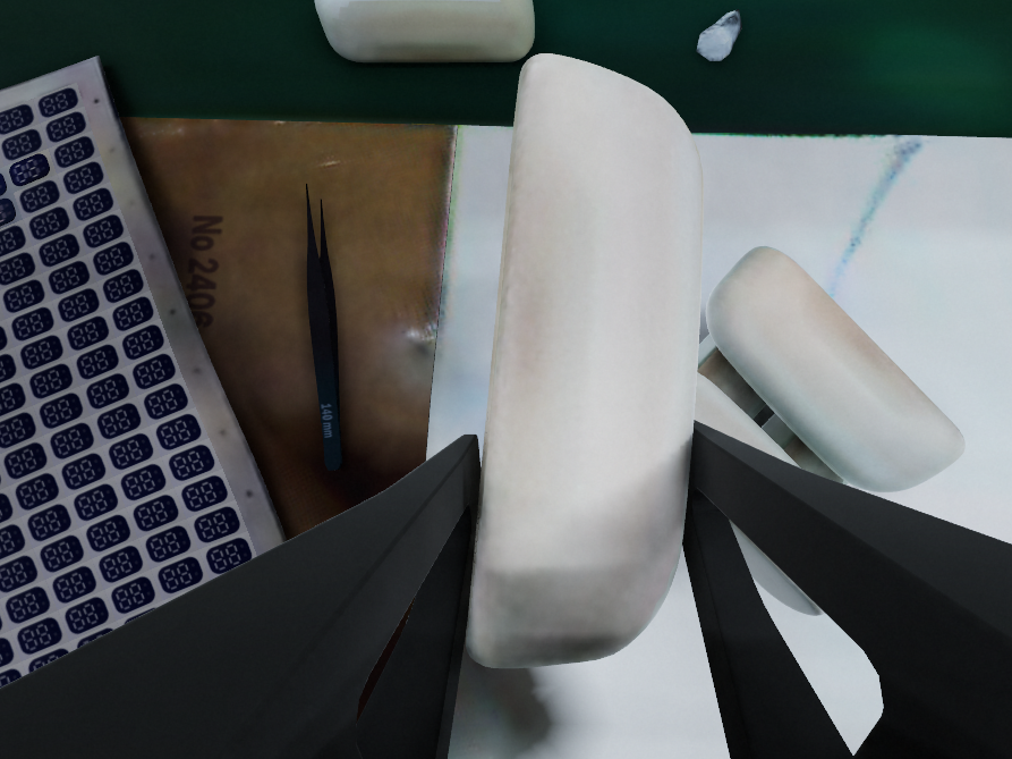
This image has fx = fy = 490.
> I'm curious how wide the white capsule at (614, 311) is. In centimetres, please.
roughly 3.6 cm
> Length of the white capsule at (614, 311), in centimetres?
roughly 9.6 cm
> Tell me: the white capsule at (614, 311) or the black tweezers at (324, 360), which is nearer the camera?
the white capsule
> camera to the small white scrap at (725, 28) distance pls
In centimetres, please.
roughly 26.6 cm
